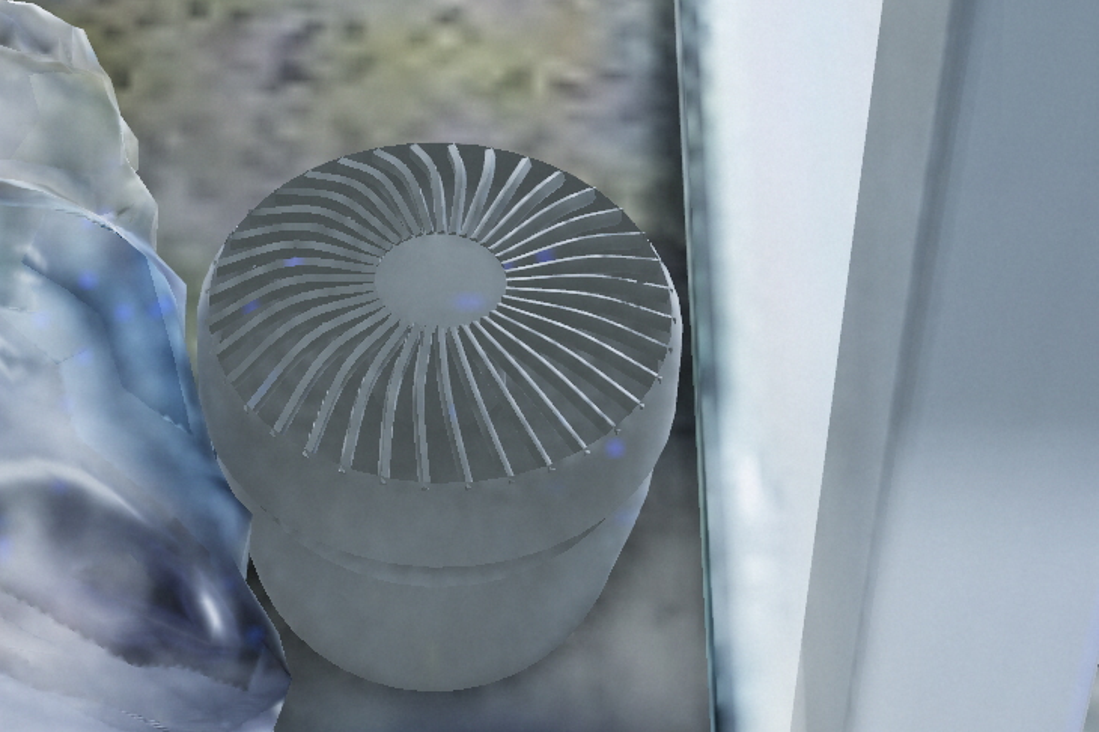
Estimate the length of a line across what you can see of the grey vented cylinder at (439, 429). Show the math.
Physical size ≈ 13.8 cm
Edge pixels: (439, 143), (439, 690)
Apparent size = 690 − 143 = 547 px
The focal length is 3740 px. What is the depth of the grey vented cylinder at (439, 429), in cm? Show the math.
Depth = focal length × physical size / apparent size = 3740 × 13.8 / 547 = 94.4 cm
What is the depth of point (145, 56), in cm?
104.0
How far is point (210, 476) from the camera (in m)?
0.858
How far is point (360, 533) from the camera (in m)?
0.840
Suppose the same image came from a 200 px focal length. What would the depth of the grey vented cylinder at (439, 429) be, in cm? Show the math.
Depth = focal length × physical size / apparent size = 200 × 13.8 / 547 = 5.0 cm
